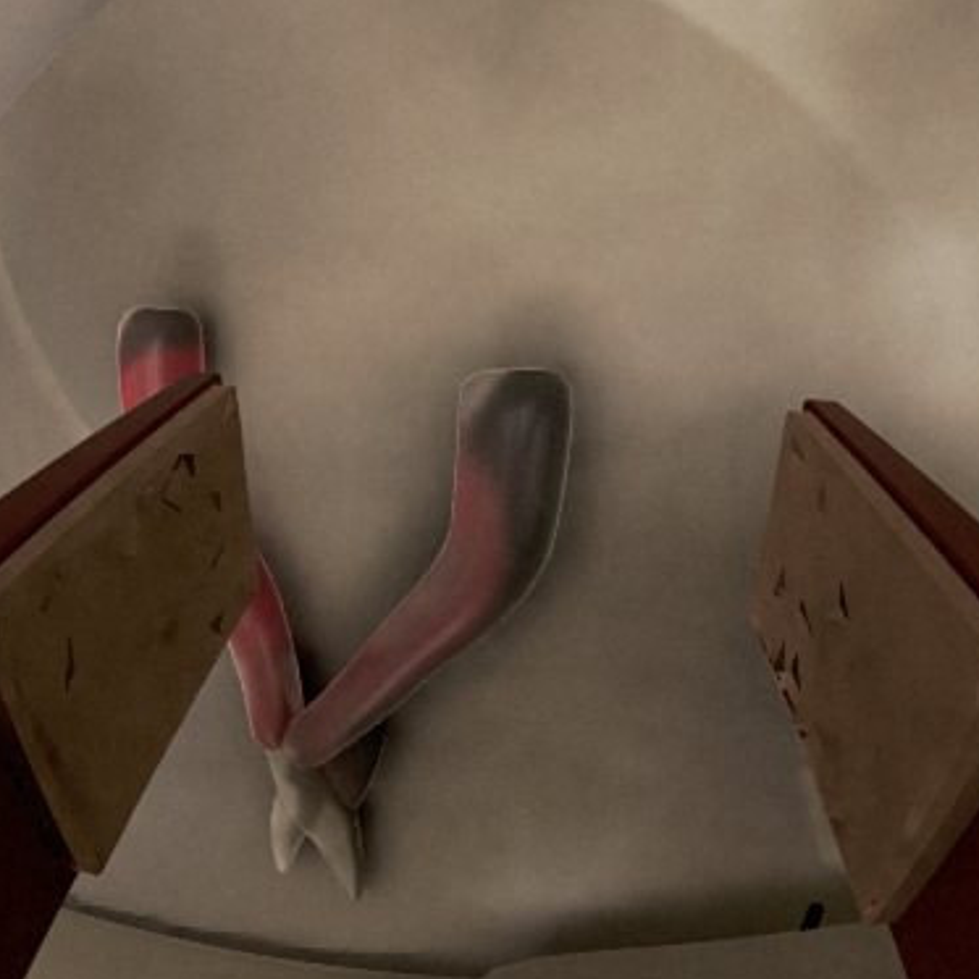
How far to the side of the end effector does the red handled pliers @ [494, 486] lie?
left by 3 mm
Describe the move, relative to the hand, that would put the fingertips at point [434, 213].
left by 13 mm, up by 23 mm, forward by 55 mm
What tool-frame translation puts the tip on point [279, 780]?
left by 46 mm, down by 77 mm, forward by 31 mm
